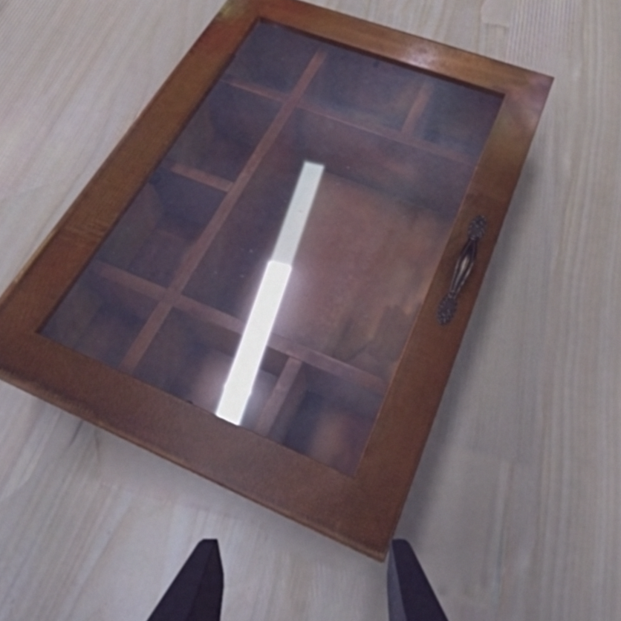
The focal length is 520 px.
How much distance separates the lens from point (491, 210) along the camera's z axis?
0.24 m

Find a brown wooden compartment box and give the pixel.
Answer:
(305,375)

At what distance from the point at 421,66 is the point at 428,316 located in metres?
0.15

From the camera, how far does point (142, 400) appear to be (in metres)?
0.21

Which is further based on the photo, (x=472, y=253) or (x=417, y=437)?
(x=472, y=253)

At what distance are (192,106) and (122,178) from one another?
0.06 meters

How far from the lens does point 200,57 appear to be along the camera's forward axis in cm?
28.9

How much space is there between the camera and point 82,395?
0.22 meters

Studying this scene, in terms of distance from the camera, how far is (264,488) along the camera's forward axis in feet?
0.66

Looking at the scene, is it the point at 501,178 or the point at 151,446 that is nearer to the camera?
the point at 151,446

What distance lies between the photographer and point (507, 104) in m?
0.27

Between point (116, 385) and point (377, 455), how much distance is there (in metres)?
0.11

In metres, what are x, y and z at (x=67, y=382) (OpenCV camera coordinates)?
(-0.099, 0.030, 0.218)

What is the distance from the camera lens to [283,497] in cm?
19.8

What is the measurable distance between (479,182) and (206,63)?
0.530 ft

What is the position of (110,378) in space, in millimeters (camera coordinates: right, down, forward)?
(-82, 28, 219)

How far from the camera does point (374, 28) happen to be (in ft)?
0.97

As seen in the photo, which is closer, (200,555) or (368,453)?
(200,555)
